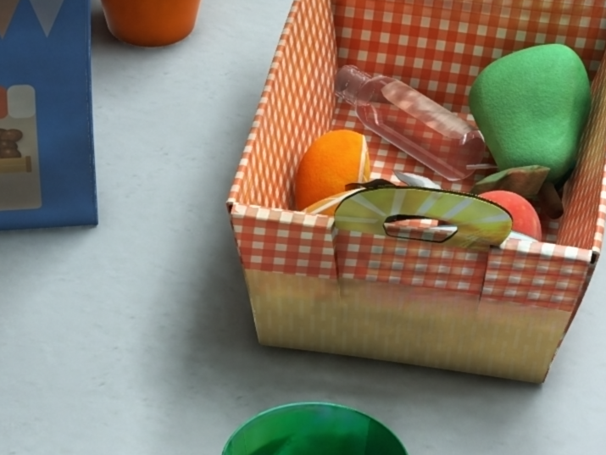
The scene depth at the spot at pixel (312, 224) is 1.15 m.
The scene depth at the spot at pixel (164, 315) is 1.24 m.
The scene depth at the small clear bottle at (403, 111) is 1.33 m.
The scene depth at the spot at pixel (499, 308) is 1.17 m.
The scene depth at the spot at pixel (102, 358) is 1.22 m.
The scene depth at the spot at pixel (130, 80) is 1.40 m.
The spot at pixel (574, 224) and the small clear bottle at (403, 111) are 0.14 m apart.
